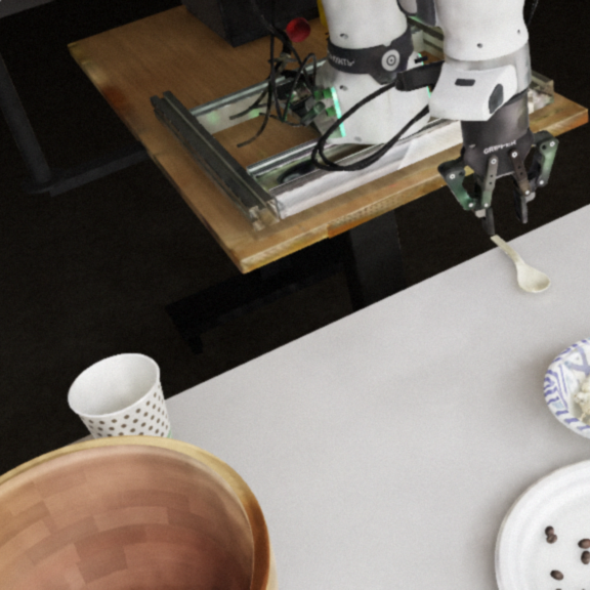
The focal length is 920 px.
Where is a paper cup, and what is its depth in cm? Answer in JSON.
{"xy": [132, 385], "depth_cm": 94.0}
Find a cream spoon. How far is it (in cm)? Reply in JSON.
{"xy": [535, 278], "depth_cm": 108.5}
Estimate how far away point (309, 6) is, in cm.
191.5
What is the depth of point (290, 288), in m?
2.399
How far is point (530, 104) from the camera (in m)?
1.396
